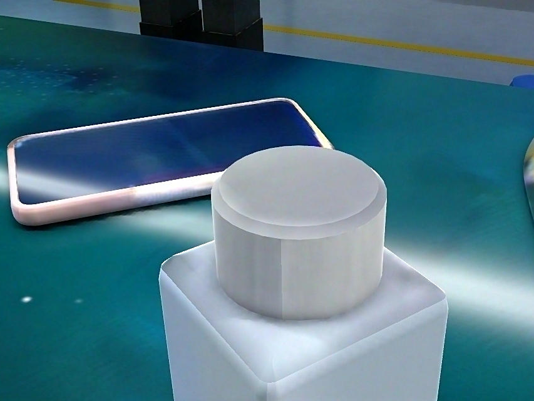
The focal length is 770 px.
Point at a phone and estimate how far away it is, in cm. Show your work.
Pixel: (183, 166)
Edges: (9, 184), (318, 128)
Size in pixels = √((318 - 9)² + (184 - 128)²) = 314 px
Real size ≈ 15.9 cm
Depth = focal length · real size / size in pixels = 770 · 15.9 / 314 = 39.0 cm
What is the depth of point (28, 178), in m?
0.369
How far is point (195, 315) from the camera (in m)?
0.182
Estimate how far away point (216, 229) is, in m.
0.173
